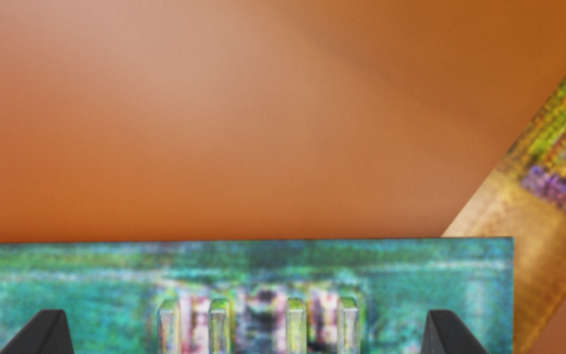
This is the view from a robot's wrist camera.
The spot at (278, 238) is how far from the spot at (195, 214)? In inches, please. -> 0.5 inches
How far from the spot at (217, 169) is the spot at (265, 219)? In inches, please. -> 0.4 inches
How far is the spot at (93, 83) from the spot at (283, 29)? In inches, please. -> 1.2 inches
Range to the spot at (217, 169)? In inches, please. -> 5.4 inches
